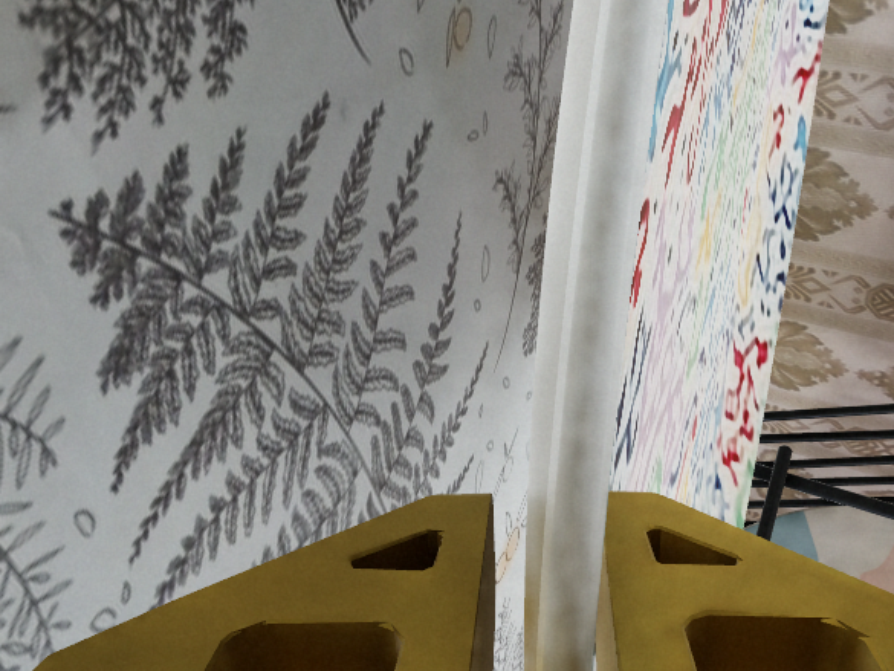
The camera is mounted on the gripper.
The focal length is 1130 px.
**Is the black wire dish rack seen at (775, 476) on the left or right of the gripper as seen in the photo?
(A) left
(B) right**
(B) right

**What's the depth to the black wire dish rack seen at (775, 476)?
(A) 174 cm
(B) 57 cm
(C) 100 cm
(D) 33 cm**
(D) 33 cm

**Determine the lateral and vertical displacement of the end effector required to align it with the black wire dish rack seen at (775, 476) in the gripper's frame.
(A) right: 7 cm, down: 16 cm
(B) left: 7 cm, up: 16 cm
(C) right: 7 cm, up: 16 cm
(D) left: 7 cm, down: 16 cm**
(A) right: 7 cm, down: 16 cm

